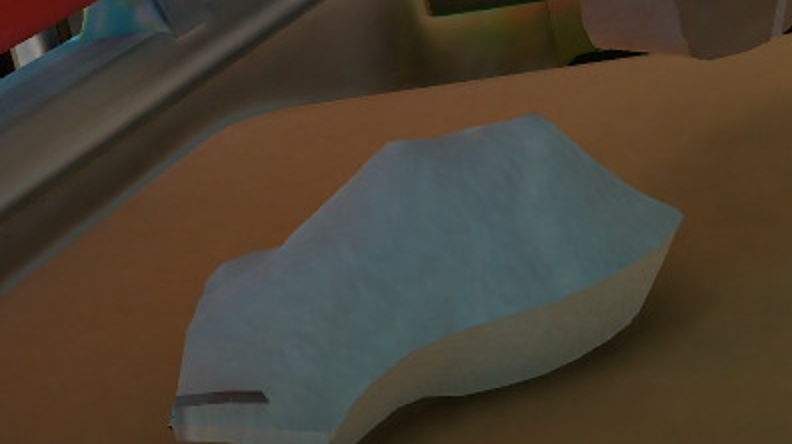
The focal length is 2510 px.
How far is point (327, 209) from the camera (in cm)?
83.8
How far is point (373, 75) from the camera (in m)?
1.586
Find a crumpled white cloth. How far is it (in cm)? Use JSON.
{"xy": [575, 245], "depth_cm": 81.7}
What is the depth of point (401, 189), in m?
0.824
